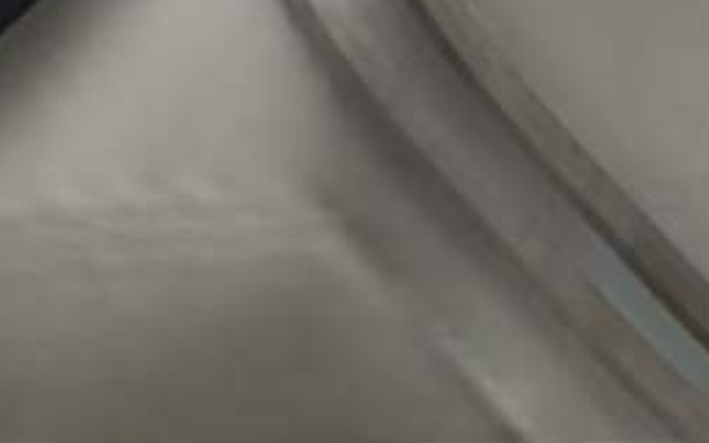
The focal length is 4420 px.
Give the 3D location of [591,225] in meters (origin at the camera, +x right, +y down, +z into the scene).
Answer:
(0.030, 0.001, 0.559)

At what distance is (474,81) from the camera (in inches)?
22.16

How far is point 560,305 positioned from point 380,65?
0.04m

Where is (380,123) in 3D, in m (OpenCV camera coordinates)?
(0.003, -0.012, 0.560)

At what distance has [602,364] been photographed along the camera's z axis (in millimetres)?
551

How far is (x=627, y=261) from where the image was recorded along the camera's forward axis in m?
0.56

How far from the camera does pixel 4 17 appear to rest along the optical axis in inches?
21.93

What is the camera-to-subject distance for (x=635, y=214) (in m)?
0.56

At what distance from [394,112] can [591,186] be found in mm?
27

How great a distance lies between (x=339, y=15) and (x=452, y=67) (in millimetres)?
16

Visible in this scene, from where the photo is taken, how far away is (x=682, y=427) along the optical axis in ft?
1.80

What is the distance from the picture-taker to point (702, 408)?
547 millimetres

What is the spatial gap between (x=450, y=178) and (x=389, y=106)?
0.48 inches

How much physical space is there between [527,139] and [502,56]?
1.2 centimetres

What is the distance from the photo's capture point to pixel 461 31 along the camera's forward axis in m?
0.56

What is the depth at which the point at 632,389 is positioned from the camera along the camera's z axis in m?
0.55

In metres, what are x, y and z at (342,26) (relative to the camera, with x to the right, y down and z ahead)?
(-0.002, -0.025, 0.562)
